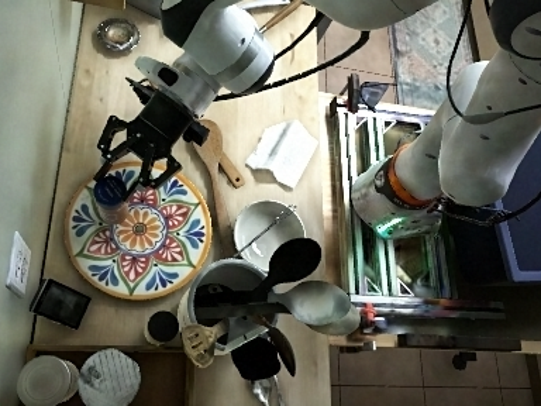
- Which is closest to the camera between the serving spoon at (213, 312) and the slotted wooden spoon at (192, 329)?
- I'd say the slotted wooden spoon.
- How far is the paprika jar at (102, 192) from me, looking through this camera in meters?
- 0.764 metres or so.
- If I'm looking through this camera, how far away is point (204, 14) in meters?
- The camera is 0.628 metres from point (204, 14).
- Of point (0, 395) and point (340, 174), which one is farther from the camera?
- Probably point (340, 174).
- Which sits in front relative to the camera, the large metal spoon at (327, 309) or point (523, 271)?
- Pretty sure it's the large metal spoon at (327, 309).
- Give me the range from the camera to point (500, 350). I need it in meters.
- Looks like 1.097 metres.
- Camera-wise, point (195, 203) or point (400, 229), which is closer?
- It's point (195, 203).
